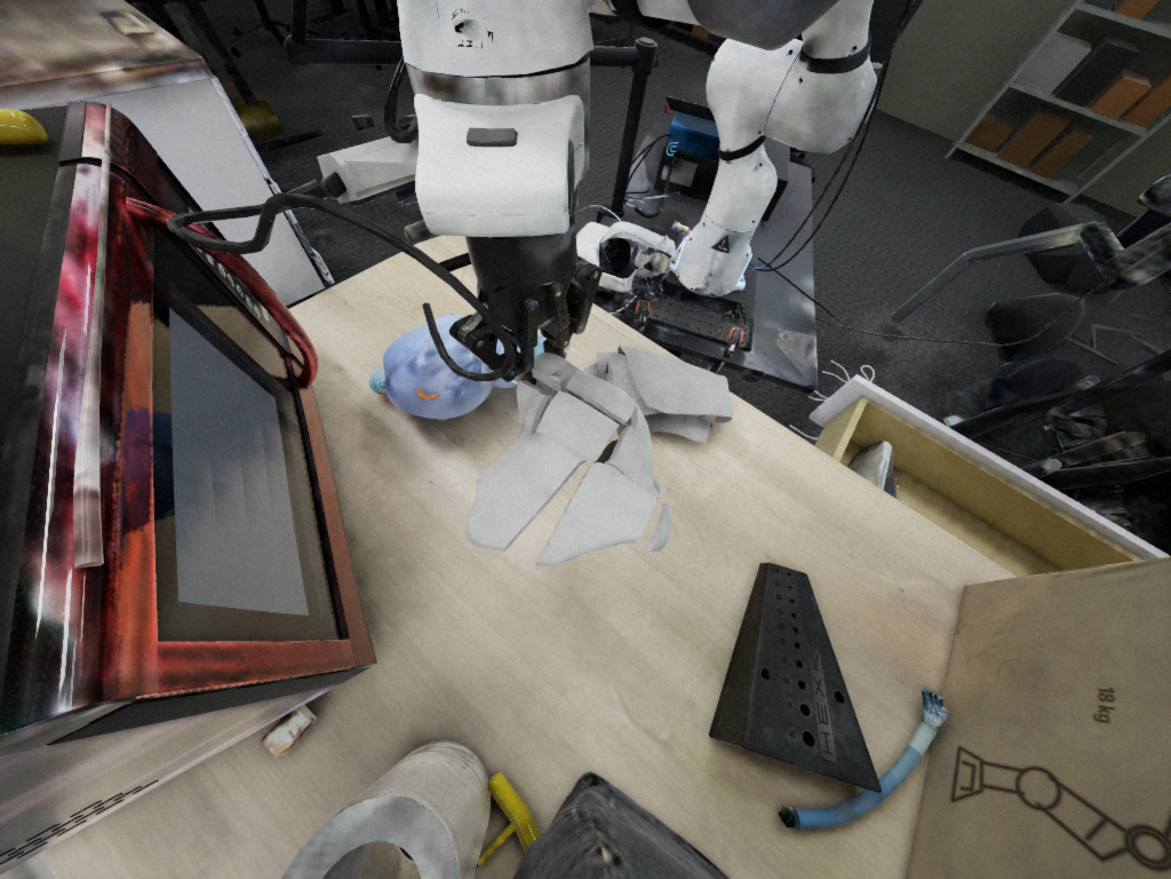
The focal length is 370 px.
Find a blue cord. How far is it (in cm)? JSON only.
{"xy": [789, 817], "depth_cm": 34.5}
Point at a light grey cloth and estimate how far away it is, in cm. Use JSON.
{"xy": [599, 508], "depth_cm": 27.9}
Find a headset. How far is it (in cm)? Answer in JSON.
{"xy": [594, 245], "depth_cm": 80.9}
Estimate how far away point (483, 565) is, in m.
0.44
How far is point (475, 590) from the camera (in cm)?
42.3
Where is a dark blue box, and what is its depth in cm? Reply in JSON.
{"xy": [698, 139], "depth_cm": 98.7}
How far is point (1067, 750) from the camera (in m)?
0.30
